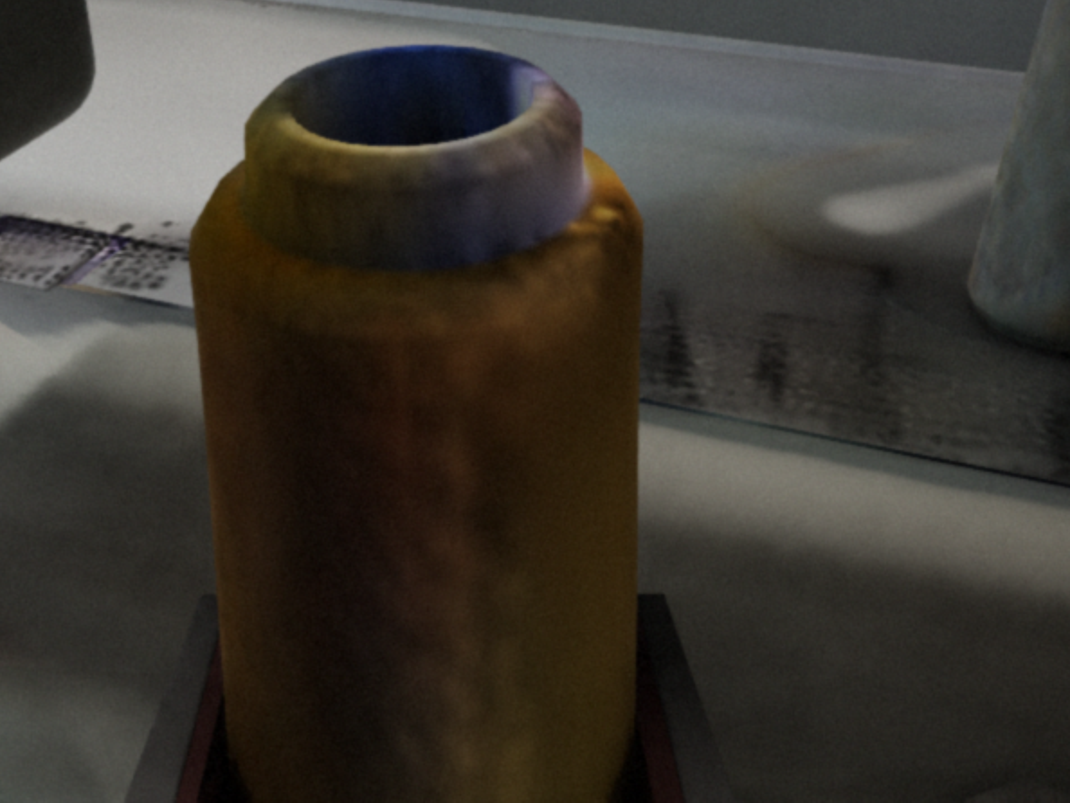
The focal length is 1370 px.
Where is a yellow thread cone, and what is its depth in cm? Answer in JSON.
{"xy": [371, 247], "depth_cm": 10.7}
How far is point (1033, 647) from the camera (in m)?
0.228
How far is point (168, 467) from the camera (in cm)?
27.4
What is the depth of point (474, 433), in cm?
11.0
